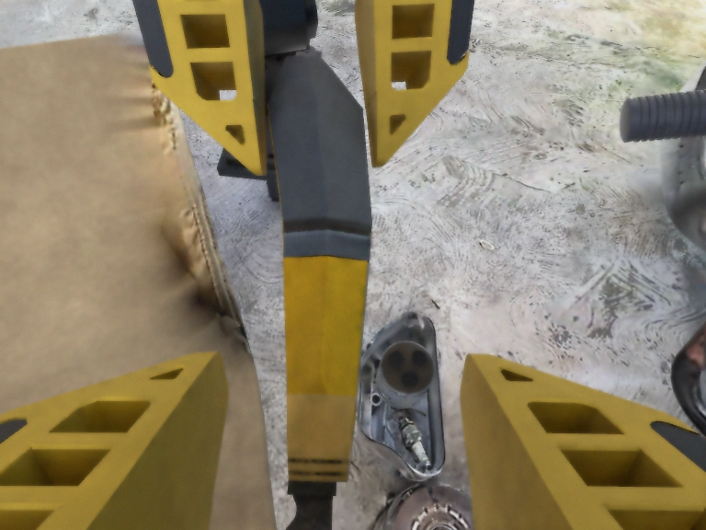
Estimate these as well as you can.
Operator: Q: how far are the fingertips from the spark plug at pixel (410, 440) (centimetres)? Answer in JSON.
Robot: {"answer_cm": 39.9}
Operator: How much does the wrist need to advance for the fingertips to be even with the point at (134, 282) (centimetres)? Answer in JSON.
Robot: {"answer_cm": 15.9}
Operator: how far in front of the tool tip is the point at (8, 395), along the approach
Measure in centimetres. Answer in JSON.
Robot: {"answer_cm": 9.6}
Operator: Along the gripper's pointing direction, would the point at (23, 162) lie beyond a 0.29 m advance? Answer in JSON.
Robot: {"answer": false}
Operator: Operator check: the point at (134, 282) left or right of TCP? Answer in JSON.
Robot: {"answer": "left"}
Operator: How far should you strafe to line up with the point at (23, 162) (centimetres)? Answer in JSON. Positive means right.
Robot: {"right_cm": -21.4}
